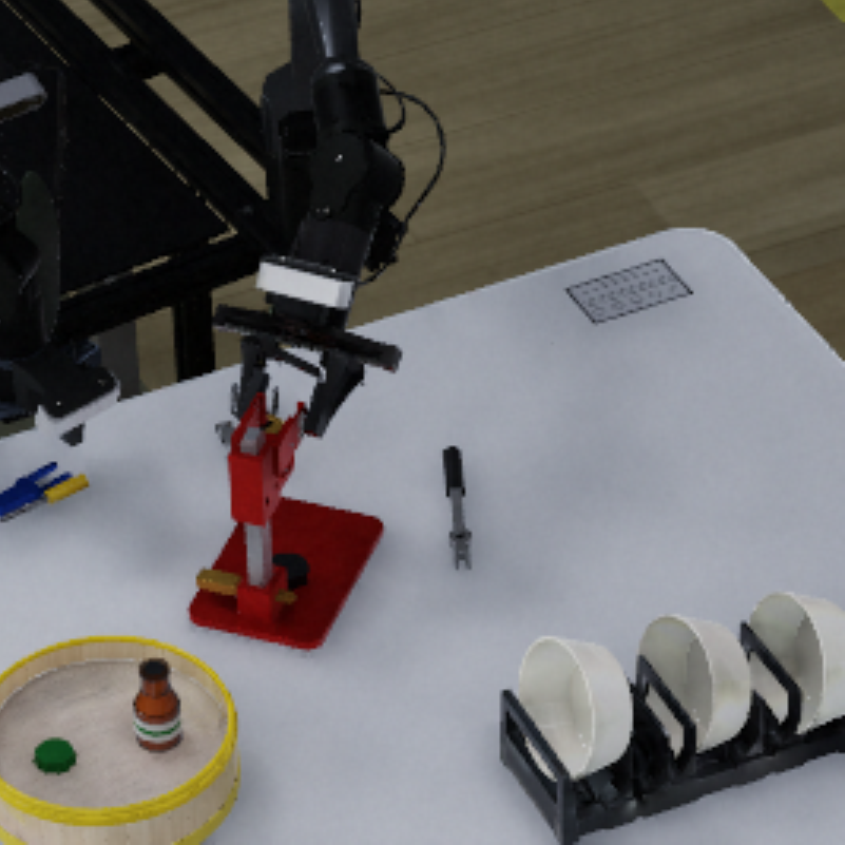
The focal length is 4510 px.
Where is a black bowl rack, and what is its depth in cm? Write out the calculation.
Pixel: (764, 754)
Opposite edges: (644, 655), (693, 799)
Span in pixels = √((693 − 644)² + (799 − 655)²) = 152 px
Actual span ≈ 12.1 cm
Distance = focal length × actual span ÷ span in pixels = 4510 × 12.1 ÷ 152 = 359.0 cm
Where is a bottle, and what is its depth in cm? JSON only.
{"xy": [159, 719], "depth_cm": 359.6}
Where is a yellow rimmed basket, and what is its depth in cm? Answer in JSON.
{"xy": [147, 821], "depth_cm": 353.4}
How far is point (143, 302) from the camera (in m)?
4.241
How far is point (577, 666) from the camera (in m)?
3.577
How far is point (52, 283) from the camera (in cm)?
380.1
